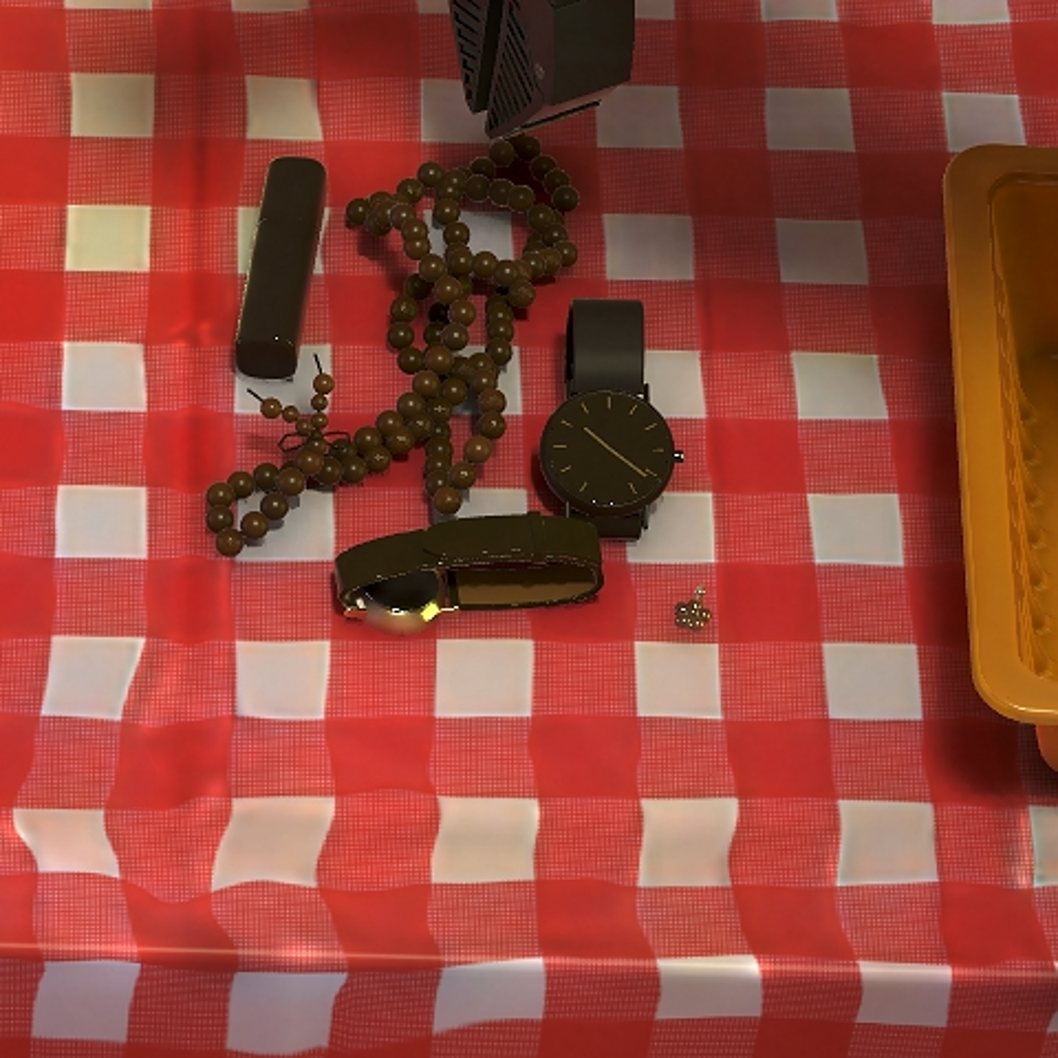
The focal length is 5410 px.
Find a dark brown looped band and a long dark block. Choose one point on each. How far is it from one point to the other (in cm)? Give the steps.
Dark brown looped band: pixel (391, 596), depth ~ 146.1 cm
Long dark block: pixel (285, 195), depth ~ 154.0 cm
Gap across the image ~ 11.7 cm
Depth gap = 154.0 - 146.1 = 7.9 cm
Straight-line distance = sqrt(gap across the image**2 + depth gap**2) = sqrt(11.7**2 + 7.9**2) = 14.1 cm
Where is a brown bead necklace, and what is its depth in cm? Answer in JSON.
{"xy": [433, 369], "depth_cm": 150.0}
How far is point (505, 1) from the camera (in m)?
1.465
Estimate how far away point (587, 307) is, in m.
1.498
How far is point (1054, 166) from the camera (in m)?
1.502
